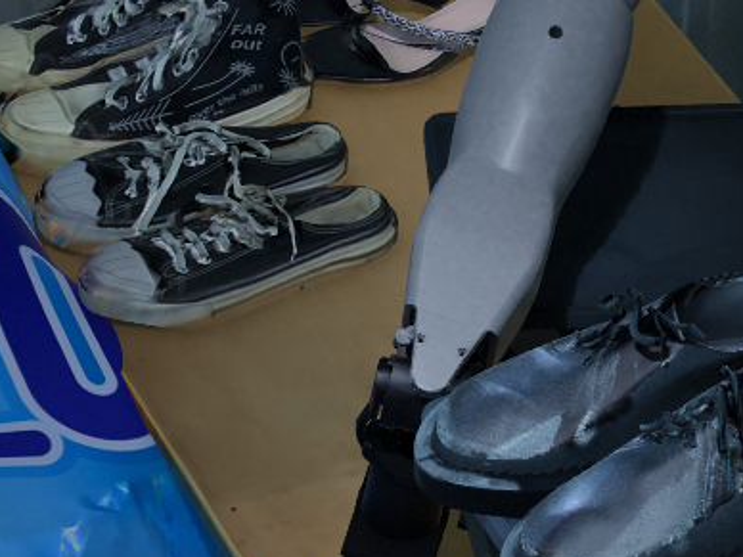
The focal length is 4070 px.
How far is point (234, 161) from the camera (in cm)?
329.0
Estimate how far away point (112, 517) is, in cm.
309.2
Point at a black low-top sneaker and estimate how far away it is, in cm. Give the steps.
Pixel: (125, 276)
Edges: (86, 307), (379, 191)
Span in pixels = √((379 - 86)² + (307 - 191)²) = 315 px
True span ≈ 26.2 cm
Distance = focal length · true span / span in pixels = 4070 · 26.2 / 315 = 338.5 cm
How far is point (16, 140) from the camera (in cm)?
334.5
